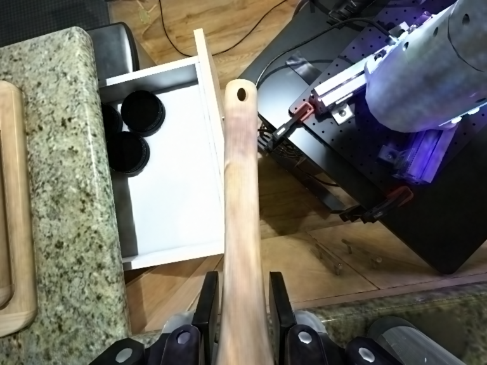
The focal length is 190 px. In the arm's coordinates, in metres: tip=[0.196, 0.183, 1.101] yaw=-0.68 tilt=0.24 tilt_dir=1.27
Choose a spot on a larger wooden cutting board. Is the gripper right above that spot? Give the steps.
Larger wooden cutting board: at (18, 194)
Going straight down, the gripper lands at: (259, 206)
Error right in the image ≈ -0.393 m
Error up in the image ≈ 0.058 m
Image right, in the arm's axes = (cos(yaw), sin(yaw)) = (cos(-0.68), sin(-0.68)) = (0.778, -0.629)
Image up, in the arm's axes = (-sin(yaw), cos(yaw)) = (0.629, 0.778)
Move = error right × image right + error up × image up = -0.393 × (0.778, -0.629) + 0.058 × (0.629, 0.778) = (-0.269, 0.292) m
Goal = tip + move = (0.196, 0.183) + (-0.269, 0.292) = (-0.073, 0.475) m
Length of the move = √((-0.269)² + 0.292²) = 0.397 m
Lined up (within 0.02 m)? 0.397 ≥ 0.02, so no
